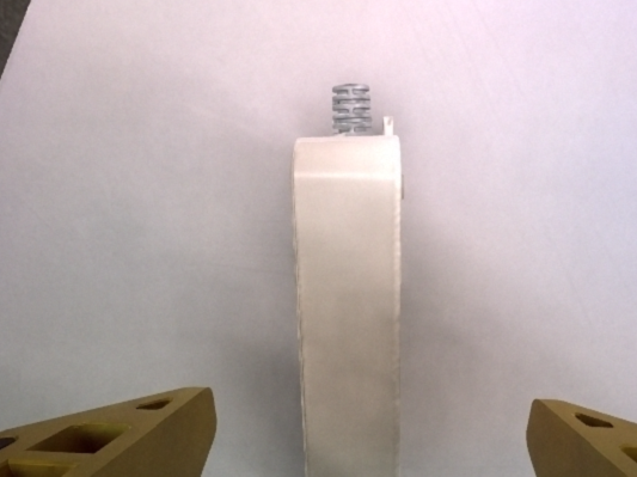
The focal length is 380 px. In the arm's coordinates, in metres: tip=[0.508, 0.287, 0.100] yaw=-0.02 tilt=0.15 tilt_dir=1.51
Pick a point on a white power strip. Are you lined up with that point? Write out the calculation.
White power strip: pixel (354, 286)
Spot straight below the gripper: (367, 384)
Offset right in the image ≈ -0.004 m
Offset up in the image ≈ 0.027 m
Image right, in the arm's axes = (cos(yaw), sin(yaw)) = (cos(-0.02), sin(-0.02)) = (1.000, -0.020)
Image up, in the arm's axes = (-sin(yaw), cos(yaw)) = (0.020, 1.000)
Move = offset right × image right + offset up × image up = -0.004 × (1.000, -0.020) + 0.027 × (0.020, 1.000) = (-0.003, 0.027) m
New position = tip + move = (0.508, 0.287) + (-0.003, 0.027) = (0.505, 0.314) m
Length of the move = √((-0.003)² + 0.027²) = 0.027 m
Lined up (within 0.02 m)? 0.027 ≥ 0.02, so no
